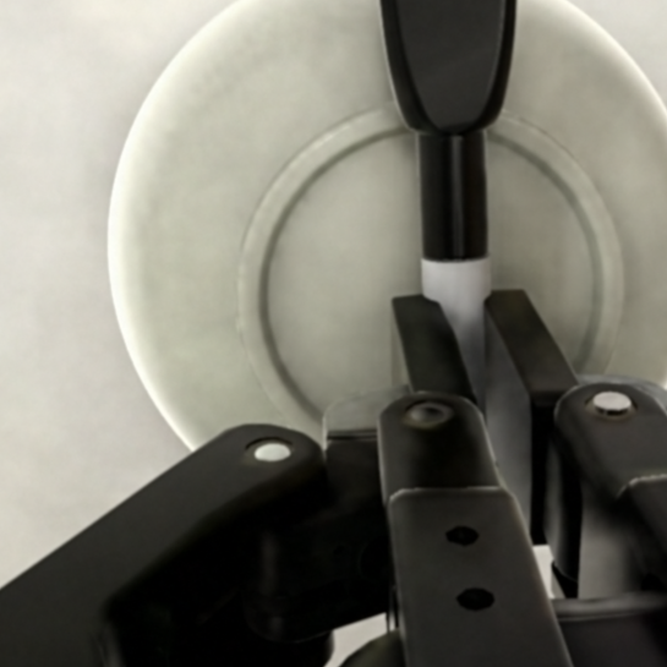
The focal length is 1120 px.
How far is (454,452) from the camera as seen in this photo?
12.1 centimetres

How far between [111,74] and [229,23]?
6.8 centimetres

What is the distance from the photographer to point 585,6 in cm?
26.2

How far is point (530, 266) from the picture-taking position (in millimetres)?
185

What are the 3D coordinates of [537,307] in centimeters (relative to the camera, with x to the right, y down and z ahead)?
(3.4, -0.4, 18.6)

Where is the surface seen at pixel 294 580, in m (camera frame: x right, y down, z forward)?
(-0.004, 0.027, 0.124)

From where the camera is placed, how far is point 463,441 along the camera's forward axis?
12.3 centimetres

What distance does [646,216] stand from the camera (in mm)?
188

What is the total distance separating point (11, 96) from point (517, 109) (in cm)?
13.3

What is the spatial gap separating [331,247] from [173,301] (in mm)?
29

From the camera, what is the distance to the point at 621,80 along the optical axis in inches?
7.45

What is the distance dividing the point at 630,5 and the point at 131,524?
201 millimetres

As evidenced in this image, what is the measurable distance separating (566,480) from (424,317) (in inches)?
1.47

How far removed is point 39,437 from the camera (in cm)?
28.0

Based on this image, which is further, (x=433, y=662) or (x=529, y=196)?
(x=529, y=196)

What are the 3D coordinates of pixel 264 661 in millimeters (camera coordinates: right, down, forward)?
(-8, 36, 127)

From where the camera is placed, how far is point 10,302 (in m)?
0.271

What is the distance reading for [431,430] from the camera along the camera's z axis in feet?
0.412

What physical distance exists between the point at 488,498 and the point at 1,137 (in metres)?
0.191
